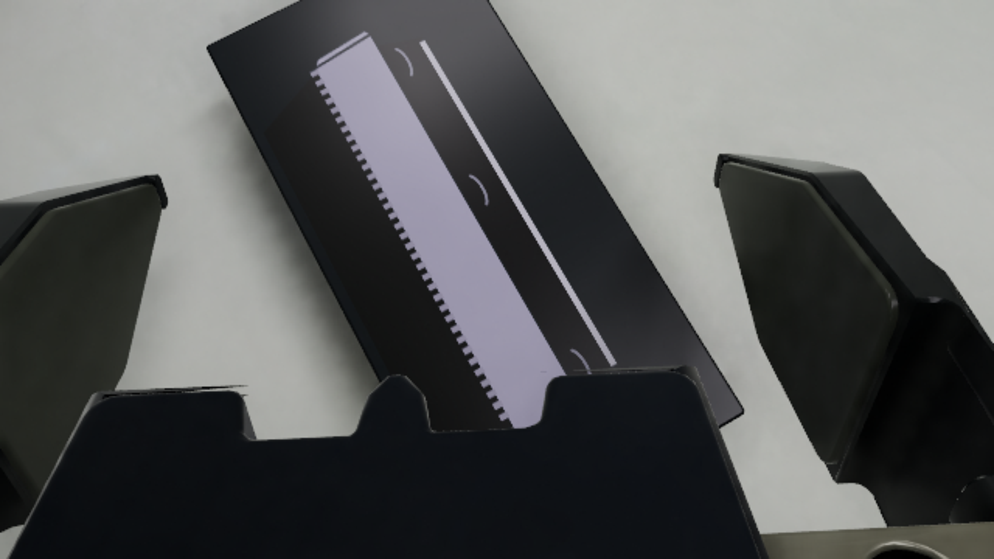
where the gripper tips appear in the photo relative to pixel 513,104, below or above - below
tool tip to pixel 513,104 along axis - 2.5 centimeters
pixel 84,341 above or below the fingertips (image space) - below
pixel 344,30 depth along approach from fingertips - 3.9 centimeters
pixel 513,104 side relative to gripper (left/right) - right
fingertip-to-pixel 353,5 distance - 4.9 centimeters
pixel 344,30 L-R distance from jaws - left by 1.9 centimeters
